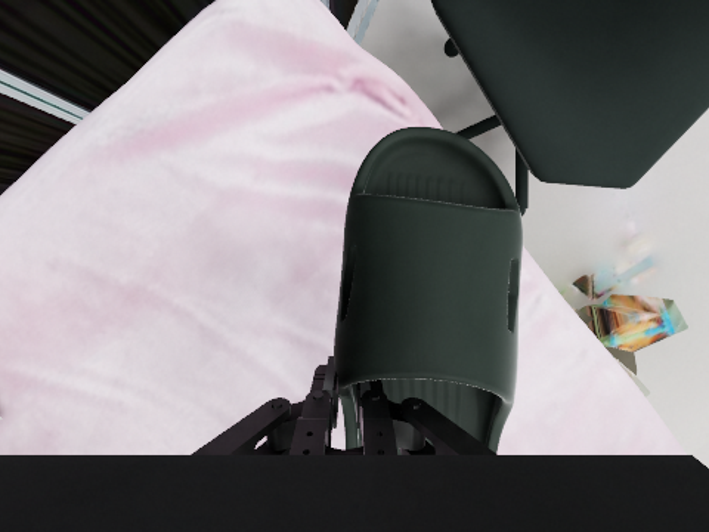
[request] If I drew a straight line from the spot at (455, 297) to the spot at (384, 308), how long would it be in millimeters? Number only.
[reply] 35
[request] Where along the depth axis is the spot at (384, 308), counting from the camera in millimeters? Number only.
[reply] 164
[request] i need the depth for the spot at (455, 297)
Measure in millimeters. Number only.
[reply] 165
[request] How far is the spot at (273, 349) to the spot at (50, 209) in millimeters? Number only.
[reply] 262
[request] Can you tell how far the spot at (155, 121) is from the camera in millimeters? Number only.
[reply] 326
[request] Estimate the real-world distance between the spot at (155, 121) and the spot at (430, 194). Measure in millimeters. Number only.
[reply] 282
